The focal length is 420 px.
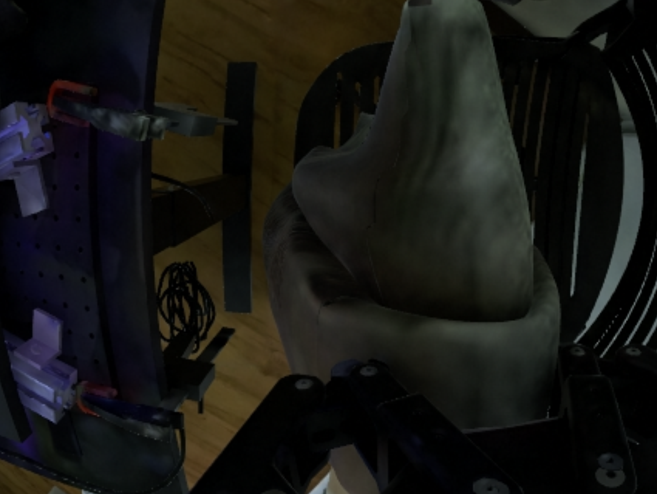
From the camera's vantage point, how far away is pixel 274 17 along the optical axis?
94.6cm

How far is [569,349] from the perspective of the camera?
0.113 meters

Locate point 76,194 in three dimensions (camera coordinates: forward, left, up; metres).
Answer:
(0.297, 0.205, 0.040)

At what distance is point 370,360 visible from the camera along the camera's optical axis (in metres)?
0.128

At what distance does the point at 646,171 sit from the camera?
44.0cm

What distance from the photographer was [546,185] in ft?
1.846

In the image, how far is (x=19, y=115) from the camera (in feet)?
0.799

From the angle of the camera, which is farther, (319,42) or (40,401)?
(319,42)

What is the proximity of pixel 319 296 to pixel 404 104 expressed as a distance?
77 millimetres

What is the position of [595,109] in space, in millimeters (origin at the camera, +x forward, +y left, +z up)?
(513, -397, 207)

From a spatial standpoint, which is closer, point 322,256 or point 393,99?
point 393,99

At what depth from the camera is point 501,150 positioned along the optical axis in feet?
0.384

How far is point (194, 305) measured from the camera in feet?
1.849

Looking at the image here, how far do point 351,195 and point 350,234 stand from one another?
0.050 feet

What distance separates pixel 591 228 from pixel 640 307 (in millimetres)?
187

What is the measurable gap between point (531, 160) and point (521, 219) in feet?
1.677

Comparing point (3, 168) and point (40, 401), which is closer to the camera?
point (3, 168)
